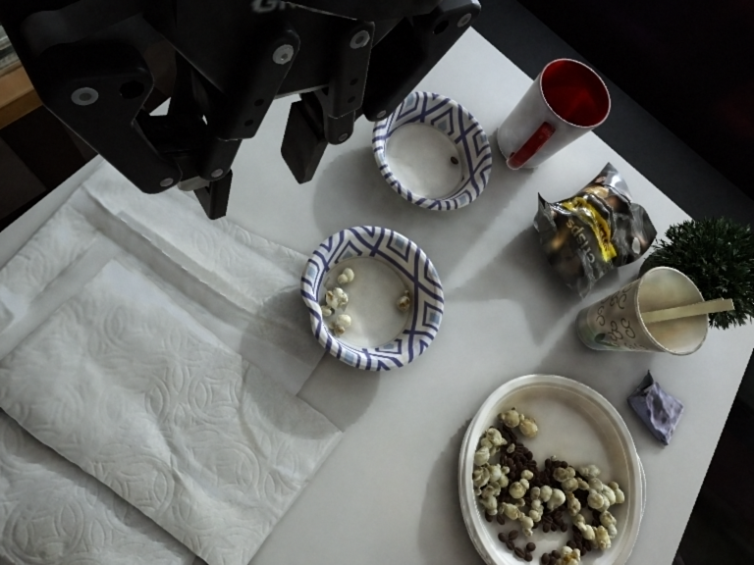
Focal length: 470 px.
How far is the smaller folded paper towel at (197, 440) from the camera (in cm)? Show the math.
Actual size ≈ 28.1 cm
Edges: (45, 320), (286, 511)
Size in pixels = √((286 − 45)² + (511 − 320)²) = 308 px
Depth = focal length × actual size ÷ size in pixels = 470 × 28.1 ÷ 308 = 42.9 cm
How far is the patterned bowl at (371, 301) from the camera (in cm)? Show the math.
Actual size ≈ 15.1 cm
Edges: (352, 227), (395, 368)
Size in pixels = √((395 − 352)² + (368 − 227)²) = 147 px
Depth = focal length × actual size ÷ size in pixels = 470 × 15.1 ÷ 147 = 48.3 cm
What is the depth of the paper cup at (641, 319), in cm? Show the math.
Actual size ≈ 8.4 cm
Edges: (640, 351), (645, 272)
Size in pixels = √((645 − 640)² + (351 − 272)²) = 79 px
Depth = focal length × actual size ÷ size in pixels = 470 × 8.4 ÷ 79 = 50.0 cm
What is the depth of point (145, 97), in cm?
11.6
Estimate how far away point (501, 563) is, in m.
0.460
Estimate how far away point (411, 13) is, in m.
0.102
